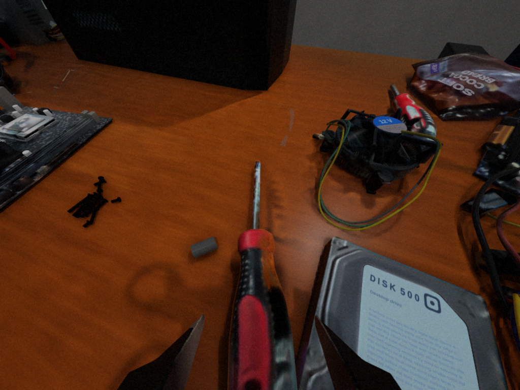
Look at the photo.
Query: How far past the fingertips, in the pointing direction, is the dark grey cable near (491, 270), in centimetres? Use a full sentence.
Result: Depth-wise, along the approach, the dark grey cable near (491, 270) lies in front of the fingers by 5 centimetres.
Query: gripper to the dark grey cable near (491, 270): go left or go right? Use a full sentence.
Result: In this image, the dark grey cable near (491, 270) sits on the gripper's right.
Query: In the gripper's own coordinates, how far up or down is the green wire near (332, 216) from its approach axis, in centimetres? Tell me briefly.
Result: The gripper should go 3 centimetres up.
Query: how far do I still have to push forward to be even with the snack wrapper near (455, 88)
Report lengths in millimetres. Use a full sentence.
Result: In the gripper's forward direction, the gap from the tips to the snack wrapper near (455, 88) measures 220 millimetres.
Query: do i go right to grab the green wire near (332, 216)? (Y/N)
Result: Y
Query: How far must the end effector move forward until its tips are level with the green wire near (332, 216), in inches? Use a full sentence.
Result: To be level with the green wire near (332, 216), the gripper must still advance 4 inches.
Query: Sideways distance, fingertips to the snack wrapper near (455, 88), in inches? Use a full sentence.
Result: For the fingers to line up with the snack wrapper near (455, 88), the hand should shift 12 inches right.
